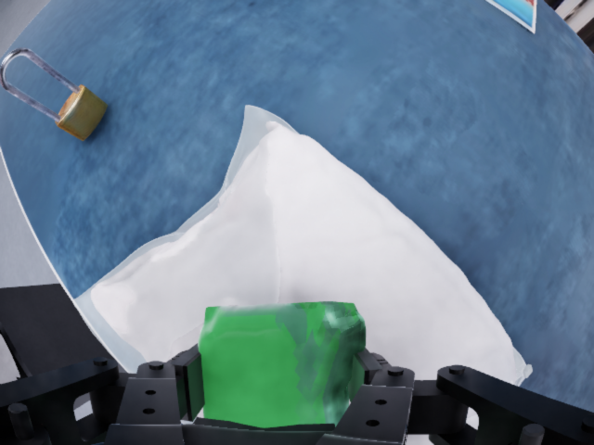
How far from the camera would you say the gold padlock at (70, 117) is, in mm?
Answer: 167 mm
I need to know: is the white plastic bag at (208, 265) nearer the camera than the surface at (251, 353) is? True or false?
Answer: false
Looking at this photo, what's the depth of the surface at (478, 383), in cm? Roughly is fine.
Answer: 6 cm
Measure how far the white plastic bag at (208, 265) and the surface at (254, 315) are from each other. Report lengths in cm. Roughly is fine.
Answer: 5 cm
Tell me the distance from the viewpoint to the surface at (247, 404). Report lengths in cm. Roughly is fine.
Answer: 9 cm
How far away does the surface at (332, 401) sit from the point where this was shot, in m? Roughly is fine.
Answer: 0.10 m
